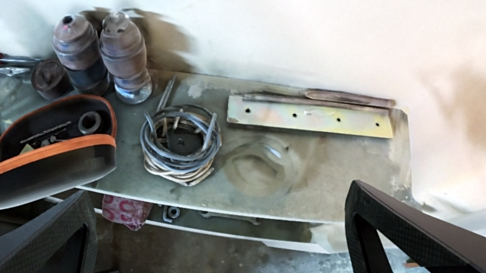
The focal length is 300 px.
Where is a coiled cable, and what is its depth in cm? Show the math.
Location: (148, 126)
Endpoints: (141, 142), (219, 135)
Size in the image = sqrt((219 - 141)**2 + (142 - 135)**2) = 78 px
Actual size ~ 8.9 cm
Depth = focal length * actual size / size in the image = 300 * 8.9 / 78 = 34.2 cm
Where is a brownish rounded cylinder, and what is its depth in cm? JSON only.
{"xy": [123, 62], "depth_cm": 30.2}
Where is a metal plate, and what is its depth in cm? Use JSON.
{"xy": [348, 122], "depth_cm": 37.1}
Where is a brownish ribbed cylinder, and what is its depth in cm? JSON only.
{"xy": [69, 45], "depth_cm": 28.9}
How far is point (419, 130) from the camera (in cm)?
34.5
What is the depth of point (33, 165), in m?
0.24
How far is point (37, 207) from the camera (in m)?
1.64
